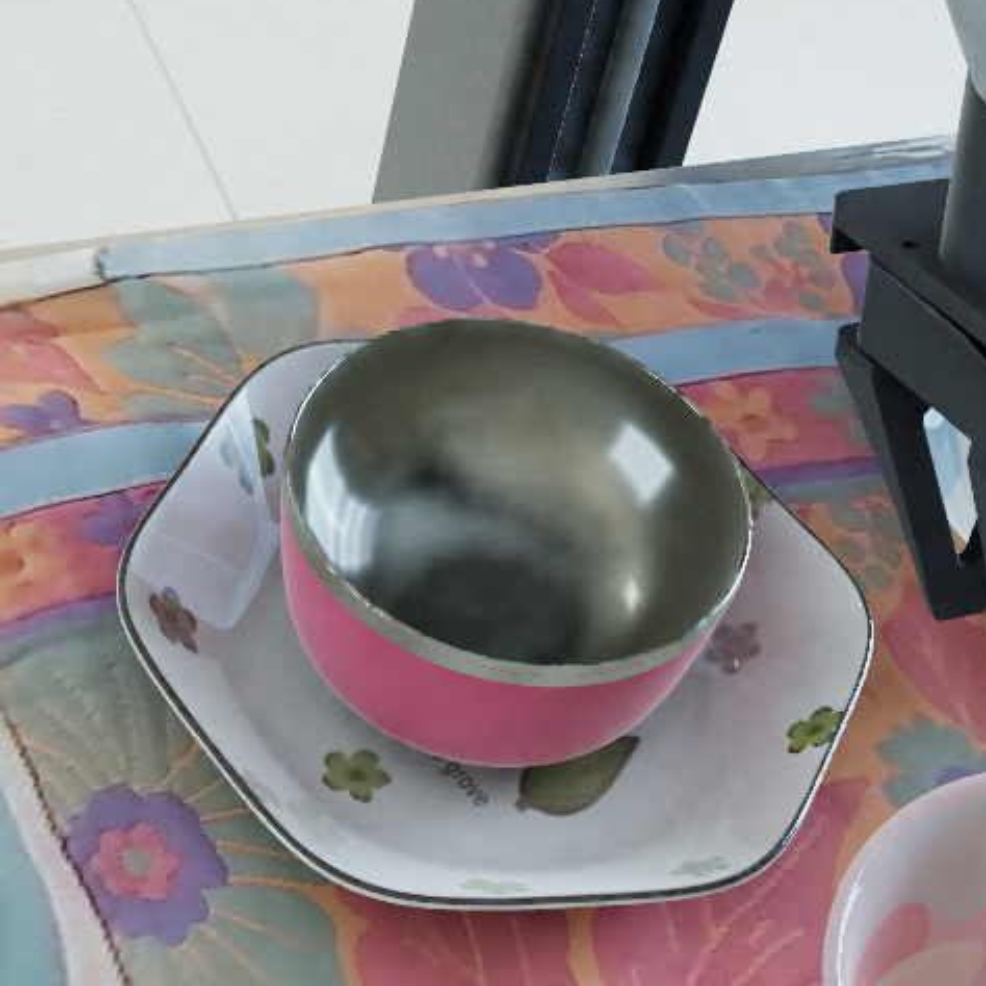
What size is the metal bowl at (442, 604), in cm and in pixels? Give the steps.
Physical size ~ 12.4 cm
Opposite edges: (281, 542), (750, 542)
Apparent size = 750 - 281 = 469 px
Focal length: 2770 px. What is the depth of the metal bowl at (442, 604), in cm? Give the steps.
Depth = focal length * physical size / apparent size = 2770 * 12.4 / 469 = 73.2 cm
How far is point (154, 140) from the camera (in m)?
2.012
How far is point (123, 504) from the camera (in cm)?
76.4
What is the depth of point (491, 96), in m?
1.203
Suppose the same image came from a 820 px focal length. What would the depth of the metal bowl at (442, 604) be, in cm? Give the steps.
Depth = focal length * physical size / apparent size = 820 * 12.4 / 469 = 21.7 cm
